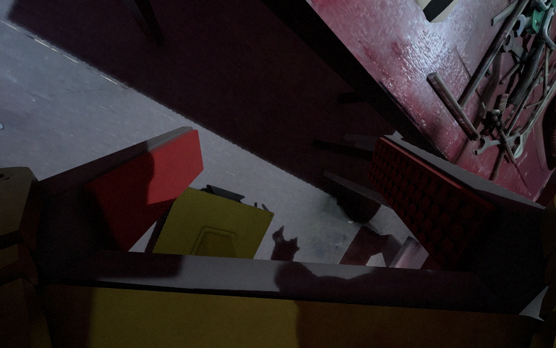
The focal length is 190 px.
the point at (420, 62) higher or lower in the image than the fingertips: higher
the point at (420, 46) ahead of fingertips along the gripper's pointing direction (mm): 200
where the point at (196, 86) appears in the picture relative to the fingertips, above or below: above
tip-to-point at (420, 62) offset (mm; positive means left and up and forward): (-176, +53, +200)
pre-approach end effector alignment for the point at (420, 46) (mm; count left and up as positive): (-171, +71)
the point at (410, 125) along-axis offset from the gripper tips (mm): 199
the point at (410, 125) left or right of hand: right
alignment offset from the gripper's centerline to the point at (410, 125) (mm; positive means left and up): (-187, -29)
